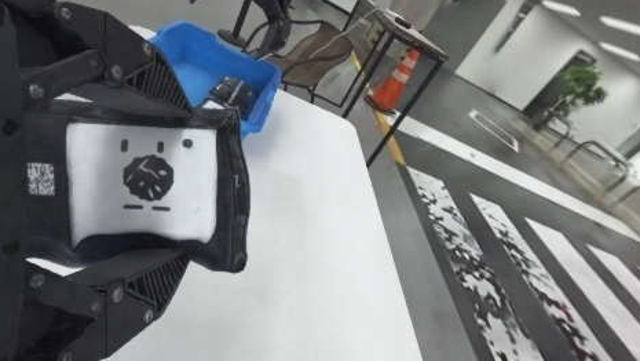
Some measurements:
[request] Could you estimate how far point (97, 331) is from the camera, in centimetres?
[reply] Point (97, 331) is at a depth of 10.7 centimetres.
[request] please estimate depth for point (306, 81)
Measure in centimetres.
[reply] Seen from the camera, point (306, 81) lies at a depth of 205.3 centimetres.
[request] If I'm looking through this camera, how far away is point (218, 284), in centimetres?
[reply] From the lens, point (218, 284) is about 36.7 centimetres away.
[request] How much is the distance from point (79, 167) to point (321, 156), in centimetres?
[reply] Between point (79, 167) and point (321, 156), the distance is 56.4 centimetres.
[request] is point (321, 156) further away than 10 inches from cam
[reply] yes
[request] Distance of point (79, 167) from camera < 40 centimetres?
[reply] yes
